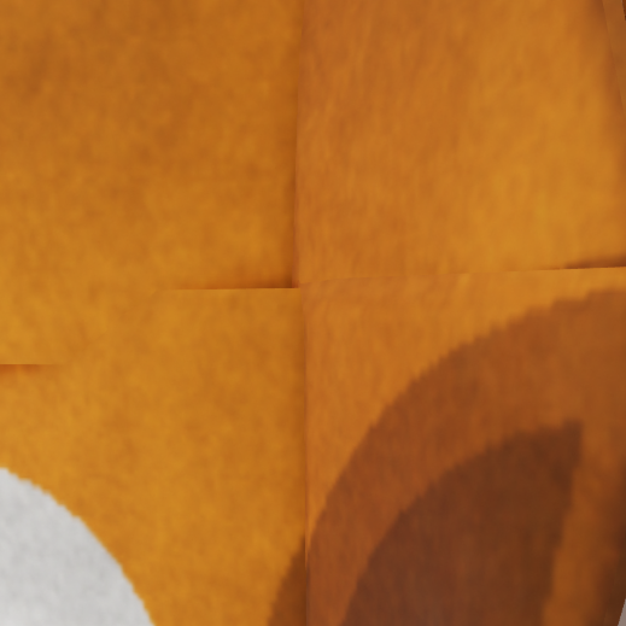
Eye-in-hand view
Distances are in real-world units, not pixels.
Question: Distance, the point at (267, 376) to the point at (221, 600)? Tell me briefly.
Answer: It's about 4.1cm.

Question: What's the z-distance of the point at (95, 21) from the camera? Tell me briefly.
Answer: It's about 17.0cm away.

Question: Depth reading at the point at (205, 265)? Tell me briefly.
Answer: 16.7cm from the camera.

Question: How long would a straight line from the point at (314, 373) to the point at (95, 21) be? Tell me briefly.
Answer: Approximately 6.9cm.

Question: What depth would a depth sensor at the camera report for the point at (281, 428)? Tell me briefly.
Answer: Close to 15.8cm.

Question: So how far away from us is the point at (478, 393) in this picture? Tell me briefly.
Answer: Around 11.9cm.

